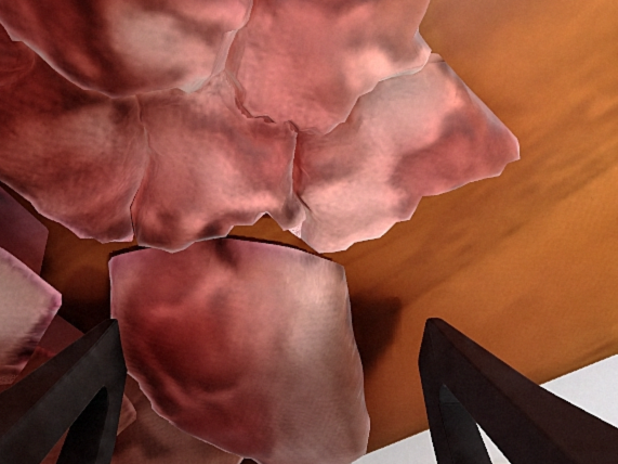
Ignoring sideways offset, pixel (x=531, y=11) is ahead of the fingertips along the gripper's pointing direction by 1 cm.
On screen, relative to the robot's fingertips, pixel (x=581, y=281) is higher.
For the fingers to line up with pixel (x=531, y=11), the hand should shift 5 cm right.
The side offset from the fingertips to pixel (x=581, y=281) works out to 7 cm right.
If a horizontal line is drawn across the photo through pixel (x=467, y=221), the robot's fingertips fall below it.
